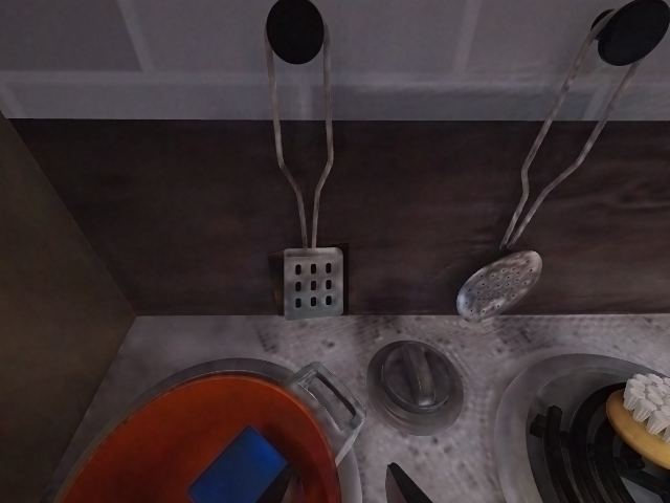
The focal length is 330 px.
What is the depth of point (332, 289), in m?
0.18
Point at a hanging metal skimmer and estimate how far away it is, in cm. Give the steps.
Location: (474, 281)
Edges: (458, 312), (540, 257)
Size in the image = √((540 − 458)² + (312 − 257)²) = 99 px
Actual size ≈ 5.3 cm
Distance = focal length × actual size ÷ size in the image = 330 × 5.3 ÷ 99 = 17.7 cm
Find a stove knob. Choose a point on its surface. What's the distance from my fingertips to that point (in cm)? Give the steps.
Where the fingertips would meet: pixel (341, 472), depth ≈ 10.5 cm
Stove knob: pixel (428, 380), depth ≈ 17.2 cm
Forward = object depth − fingertip depth = 17.2 − 10.5 = 6.7 cm
Right of the fingertips ≈ 4.6 cm
Down from the fingertips ≈ -0.2 cm
Distance = √(forward² + right² + down²) = √(6.7² + 4.6² + (-0.2)²) = 8.1 cm
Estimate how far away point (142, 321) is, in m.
0.22
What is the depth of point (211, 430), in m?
0.15
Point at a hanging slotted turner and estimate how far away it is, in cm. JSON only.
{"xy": [314, 254], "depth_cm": 17.3}
